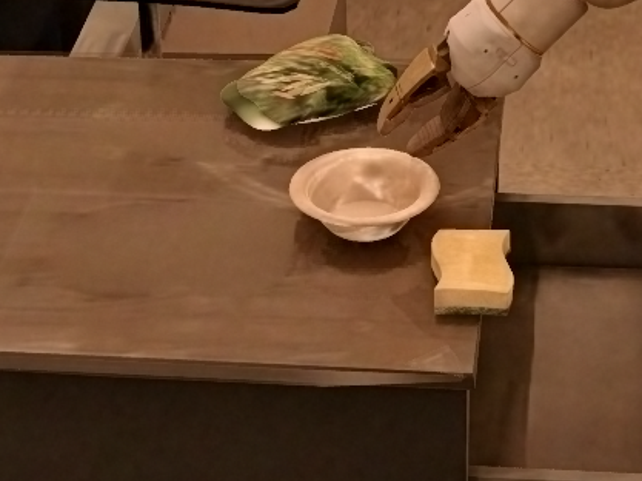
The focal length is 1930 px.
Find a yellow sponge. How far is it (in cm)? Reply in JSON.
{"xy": [454, 265], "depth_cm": 184.4}
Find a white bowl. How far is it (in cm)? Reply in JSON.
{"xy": [368, 205], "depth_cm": 199.4}
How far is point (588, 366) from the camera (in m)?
2.155
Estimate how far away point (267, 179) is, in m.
2.049
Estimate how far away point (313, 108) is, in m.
2.096
